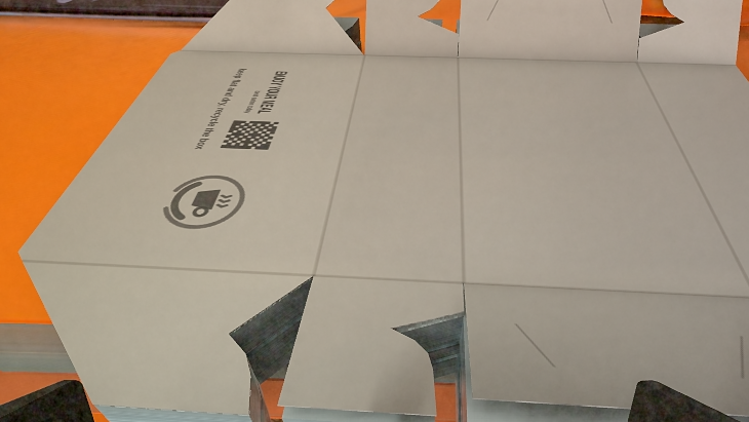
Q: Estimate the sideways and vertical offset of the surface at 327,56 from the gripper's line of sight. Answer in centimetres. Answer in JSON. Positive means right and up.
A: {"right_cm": -3.4, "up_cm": 4.1}
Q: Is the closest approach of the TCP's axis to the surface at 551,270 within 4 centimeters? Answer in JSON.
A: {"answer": false}
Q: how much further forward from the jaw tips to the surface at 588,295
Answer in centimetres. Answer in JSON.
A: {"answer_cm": 8.5}
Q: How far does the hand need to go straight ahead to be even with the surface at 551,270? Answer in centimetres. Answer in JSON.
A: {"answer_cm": 9.7}
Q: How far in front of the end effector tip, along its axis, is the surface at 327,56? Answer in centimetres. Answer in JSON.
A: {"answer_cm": 25.3}
